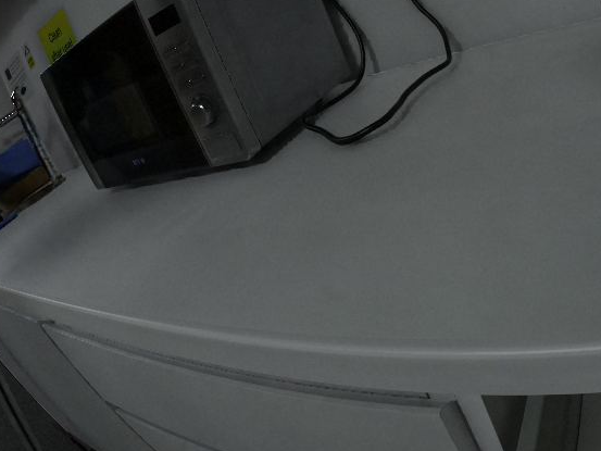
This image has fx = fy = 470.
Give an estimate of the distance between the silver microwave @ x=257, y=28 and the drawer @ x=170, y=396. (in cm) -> Estimated: 45.0 centimetres.
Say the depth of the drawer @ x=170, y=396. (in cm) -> Estimated at 46.7 centimetres.
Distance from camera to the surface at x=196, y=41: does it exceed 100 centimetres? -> No.
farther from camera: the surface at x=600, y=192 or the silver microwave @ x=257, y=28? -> The silver microwave @ x=257, y=28, it's more distant.
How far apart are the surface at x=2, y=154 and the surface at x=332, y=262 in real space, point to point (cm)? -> It's about 157.2 centimetres.
